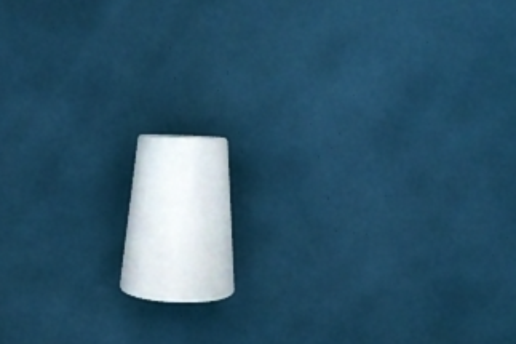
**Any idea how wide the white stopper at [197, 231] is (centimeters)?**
2

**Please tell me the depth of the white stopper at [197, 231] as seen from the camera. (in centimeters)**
13

